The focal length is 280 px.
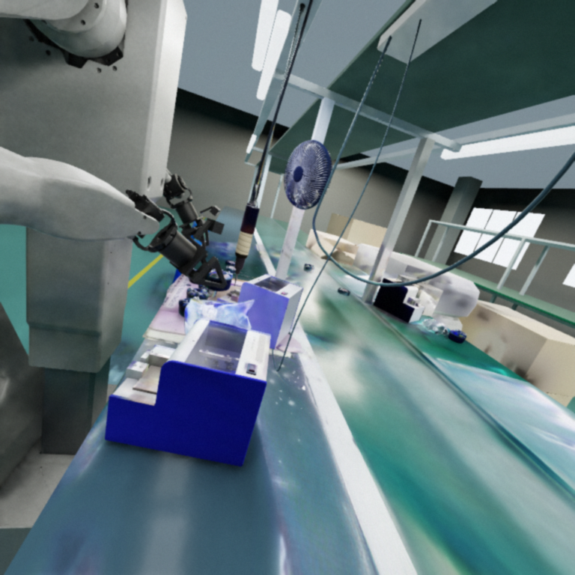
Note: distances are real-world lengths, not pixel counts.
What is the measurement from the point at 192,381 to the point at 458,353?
1.063 meters

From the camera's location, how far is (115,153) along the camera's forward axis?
0.561 meters

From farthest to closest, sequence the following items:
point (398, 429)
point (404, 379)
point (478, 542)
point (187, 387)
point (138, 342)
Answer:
1. point (138, 342)
2. point (404, 379)
3. point (398, 429)
4. point (478, 542)
5. point (187, 387)

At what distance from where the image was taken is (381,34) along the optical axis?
66.6 cm

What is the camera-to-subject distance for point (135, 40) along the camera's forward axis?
508 millimetres

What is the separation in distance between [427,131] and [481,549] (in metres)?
1.316

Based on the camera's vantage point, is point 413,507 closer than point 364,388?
Yes

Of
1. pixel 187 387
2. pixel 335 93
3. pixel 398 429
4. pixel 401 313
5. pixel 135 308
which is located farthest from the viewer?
pixel 135 308

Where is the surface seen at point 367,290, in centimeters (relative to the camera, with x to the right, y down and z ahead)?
(39.3, 1.6, 136.1)

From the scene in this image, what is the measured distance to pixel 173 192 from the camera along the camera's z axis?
2.932 ft

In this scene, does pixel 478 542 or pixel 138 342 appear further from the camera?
pixel 138 342

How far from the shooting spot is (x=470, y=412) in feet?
2.285

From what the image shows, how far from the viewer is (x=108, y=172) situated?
0.569 metres

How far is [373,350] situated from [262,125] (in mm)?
1696

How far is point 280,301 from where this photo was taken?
67.7cm

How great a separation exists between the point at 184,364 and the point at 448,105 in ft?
3.624

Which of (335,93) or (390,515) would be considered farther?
(335,93)

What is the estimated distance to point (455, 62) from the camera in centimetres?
69.1

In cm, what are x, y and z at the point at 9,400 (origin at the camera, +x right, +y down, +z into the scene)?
(-71.5, 29.2, 71.6)

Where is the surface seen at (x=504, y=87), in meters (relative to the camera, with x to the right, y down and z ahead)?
(0.573, -0.527, 0.736)

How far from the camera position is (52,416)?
0.764 metres

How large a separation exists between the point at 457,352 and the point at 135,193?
1169 mm

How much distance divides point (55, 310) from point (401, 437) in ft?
2.622
